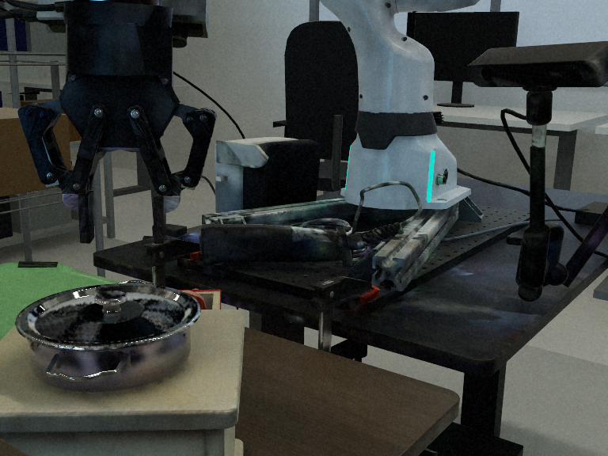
Of the two, the long black bar near column 271, row 247 and the round silver cookware near column 75, row 312, which one is farther back?
1: the long black bar 2: the round silver cookware
=> 1: the long black bar
Quick one: depth of the spot at column 562, row 415?
1: 490 mm 2: 1986 mm 3: 986 mm 4: 243 mm
=> 2: 1986 mm
Depth order question: does the spot at column 76, row 437 come after the spot at column 549, row 199 going away from the camera?
1: Yes 2: No
=> 2: No
Which has the larger depth value, the spot at column 412, row 276 or the spot at column 203, row 157?
1: the spot at column 412, row 276 2: the spot at column 203, row 157
=> 1: the spot at column 412, row 276
What's the depth of the spot at column 333, row 342 in this frame?
1: 10932 mm 2: 2446 mm 3: 5171 mm 4: 23112 mm
=> 2: 2446 mm
distance from camera to the spot at column 206, row 408?
1: 545 mm 2: 864 mm 3: 343 mm 4: 1372 mm
=> 3: 343 mm
